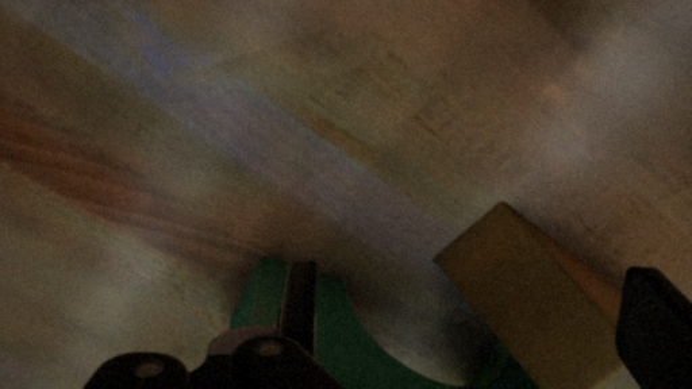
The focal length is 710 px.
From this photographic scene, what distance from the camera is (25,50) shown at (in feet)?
0.744

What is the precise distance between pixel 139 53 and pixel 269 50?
42mm

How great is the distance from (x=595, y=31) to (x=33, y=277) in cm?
22.8

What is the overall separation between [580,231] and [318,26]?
5.25 inches

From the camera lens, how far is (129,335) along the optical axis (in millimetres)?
299

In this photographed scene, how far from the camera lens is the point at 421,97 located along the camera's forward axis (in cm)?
24.3

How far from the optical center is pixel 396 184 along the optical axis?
0.262 metres

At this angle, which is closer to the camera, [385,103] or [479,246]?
[385,103]

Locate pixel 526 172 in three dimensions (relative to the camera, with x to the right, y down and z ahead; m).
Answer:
(0.067, -0.008, 0.262)

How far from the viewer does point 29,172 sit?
252 millimetres

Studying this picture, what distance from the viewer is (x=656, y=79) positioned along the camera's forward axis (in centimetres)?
24.3

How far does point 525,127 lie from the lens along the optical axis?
0.251 m

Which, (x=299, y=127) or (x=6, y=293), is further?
(x=6, y=293)

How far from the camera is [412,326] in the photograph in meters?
0.304

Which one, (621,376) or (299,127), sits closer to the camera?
(299,127)

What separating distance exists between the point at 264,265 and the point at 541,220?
0.109 metres

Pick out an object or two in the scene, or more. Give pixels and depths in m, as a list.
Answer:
- triangle block (554,341): 0.259 m

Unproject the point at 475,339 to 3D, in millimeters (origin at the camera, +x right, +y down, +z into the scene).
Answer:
(57, 64, 310)
